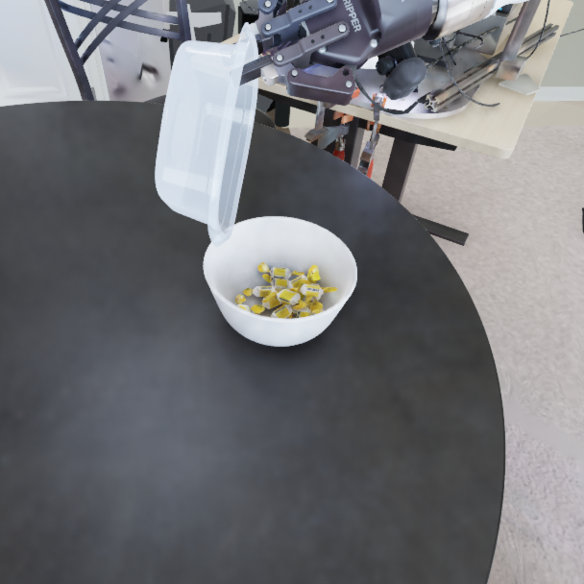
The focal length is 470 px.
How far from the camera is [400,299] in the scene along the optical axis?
576mm

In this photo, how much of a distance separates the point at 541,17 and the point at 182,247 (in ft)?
4.724

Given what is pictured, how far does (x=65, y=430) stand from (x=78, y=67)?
129.9 cm

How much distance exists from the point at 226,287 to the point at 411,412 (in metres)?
0.240

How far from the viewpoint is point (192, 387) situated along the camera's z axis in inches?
18.23

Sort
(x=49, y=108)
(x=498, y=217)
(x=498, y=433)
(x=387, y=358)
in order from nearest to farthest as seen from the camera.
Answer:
(x=498, y=433) → (x=387, y=358) → (x=49, y=108) → (x=498, y=217)

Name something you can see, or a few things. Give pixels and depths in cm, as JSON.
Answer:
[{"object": "clear lunch box", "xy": [206, 167], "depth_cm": 34.9}]

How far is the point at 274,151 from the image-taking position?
802 millimetres

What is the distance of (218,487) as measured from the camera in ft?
1.299

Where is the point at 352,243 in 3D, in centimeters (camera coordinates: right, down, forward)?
(8.3, -6.6, 64.4)

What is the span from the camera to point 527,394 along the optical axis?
1400 mm

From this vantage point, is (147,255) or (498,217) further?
(498,217)

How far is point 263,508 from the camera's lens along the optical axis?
387mm

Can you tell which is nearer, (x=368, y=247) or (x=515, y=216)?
(x=368, y=247)

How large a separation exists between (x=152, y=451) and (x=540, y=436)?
1.229 m

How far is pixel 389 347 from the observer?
521mm

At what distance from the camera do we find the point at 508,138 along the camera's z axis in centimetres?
86.3

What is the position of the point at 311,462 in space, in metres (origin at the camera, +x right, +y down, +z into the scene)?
(0.018, 0.154, 0.419)
